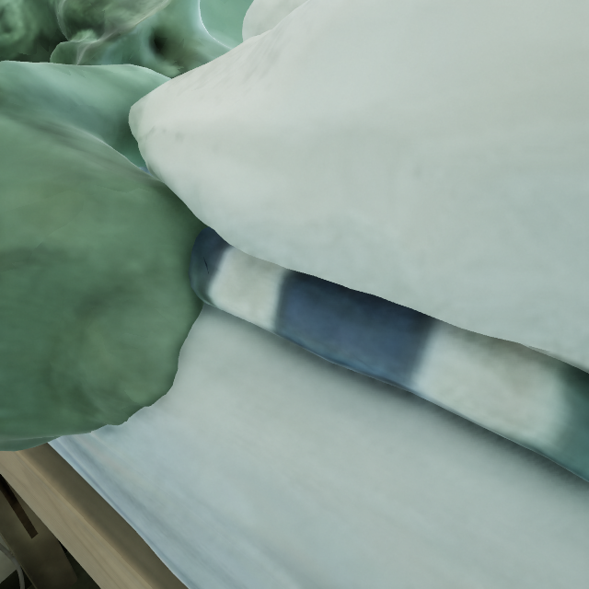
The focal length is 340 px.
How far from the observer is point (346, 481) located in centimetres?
7.6

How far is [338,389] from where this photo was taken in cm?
8.7

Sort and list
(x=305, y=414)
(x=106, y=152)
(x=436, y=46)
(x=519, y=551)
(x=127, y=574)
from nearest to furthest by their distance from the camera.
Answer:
(x=436, y=46) → (x=519, y=551) → (x=305, y=414) → (x=106, y=152) → (x=127, y=574)

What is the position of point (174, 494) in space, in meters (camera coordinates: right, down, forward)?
(-0.037, 0.062, 0.107)

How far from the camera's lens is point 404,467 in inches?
2.88

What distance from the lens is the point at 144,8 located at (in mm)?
203

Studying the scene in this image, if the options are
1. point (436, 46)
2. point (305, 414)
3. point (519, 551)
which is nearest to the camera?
point (436, 46)

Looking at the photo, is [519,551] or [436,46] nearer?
[436,46]

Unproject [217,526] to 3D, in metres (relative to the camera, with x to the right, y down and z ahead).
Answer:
(-0.022, 0.066, 0.098)

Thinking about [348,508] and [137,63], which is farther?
[137,63]

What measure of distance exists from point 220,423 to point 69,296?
0.176 ft

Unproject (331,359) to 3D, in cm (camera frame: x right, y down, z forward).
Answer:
(1.0, 1.7, 9.1)

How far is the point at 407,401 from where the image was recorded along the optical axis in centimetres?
8.3

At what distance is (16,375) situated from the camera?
0.311ft

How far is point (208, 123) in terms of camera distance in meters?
0.081

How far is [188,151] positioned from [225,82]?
0.024 metres

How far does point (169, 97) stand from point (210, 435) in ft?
0.362

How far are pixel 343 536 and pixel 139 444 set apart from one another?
0.068 m

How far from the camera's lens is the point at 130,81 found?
0.154 meters

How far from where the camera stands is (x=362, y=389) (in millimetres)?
87

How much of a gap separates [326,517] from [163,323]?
2.65 inches

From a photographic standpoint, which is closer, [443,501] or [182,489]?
[443,501]

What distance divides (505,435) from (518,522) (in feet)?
0.049
